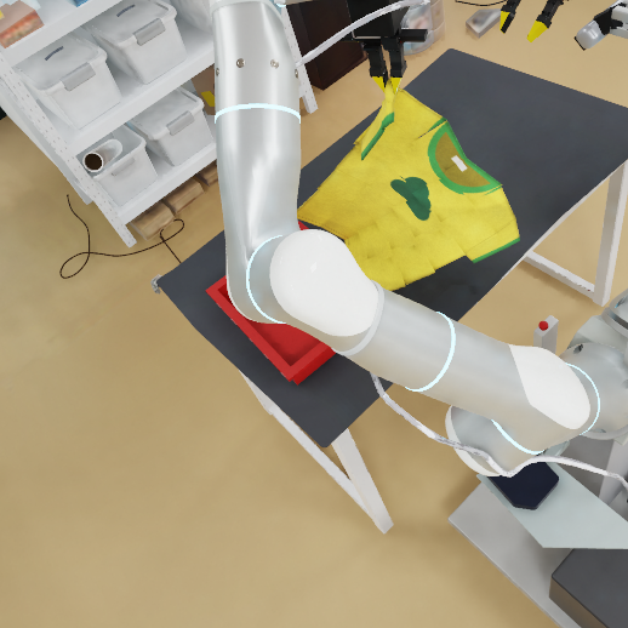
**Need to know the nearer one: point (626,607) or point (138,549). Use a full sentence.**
Comparing point (626,607) with point (138,549), the nearer to the camera is point (626,607).

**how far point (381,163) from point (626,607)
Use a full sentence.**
The 3D distance between point (381,163) and point (626,607) comes to 3.5 feet.

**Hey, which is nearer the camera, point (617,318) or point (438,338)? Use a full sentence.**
Of point (617,318) and point (438,338), the lower depth value goes to point (438,338).

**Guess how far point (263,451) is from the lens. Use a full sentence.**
The distance between the lens and point (263,451) is 7.0 feet.

